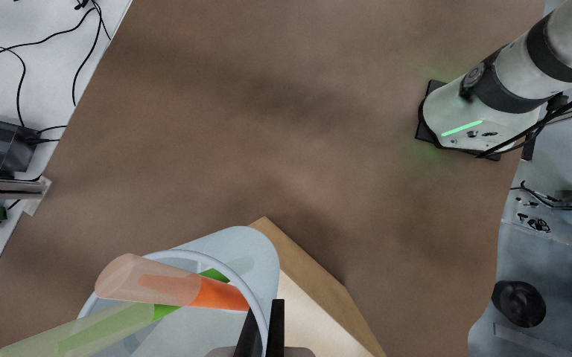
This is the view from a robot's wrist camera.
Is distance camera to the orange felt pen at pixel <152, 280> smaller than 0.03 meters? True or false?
False

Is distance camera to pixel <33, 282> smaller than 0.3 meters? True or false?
False

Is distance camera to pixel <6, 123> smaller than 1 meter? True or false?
True

